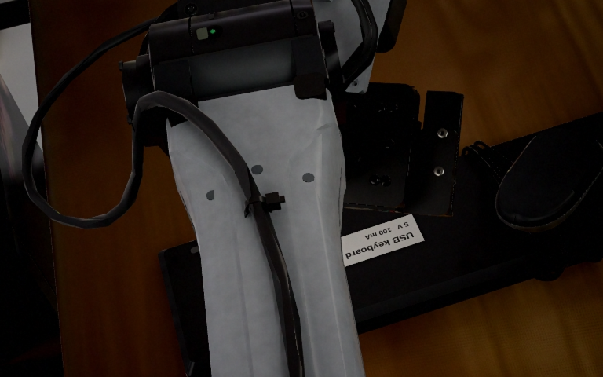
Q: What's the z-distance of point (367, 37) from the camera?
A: 549 mm
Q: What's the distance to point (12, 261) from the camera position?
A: 1271 mm
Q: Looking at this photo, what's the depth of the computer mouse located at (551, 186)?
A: 833 mm
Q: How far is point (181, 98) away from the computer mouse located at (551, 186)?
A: 487 mm
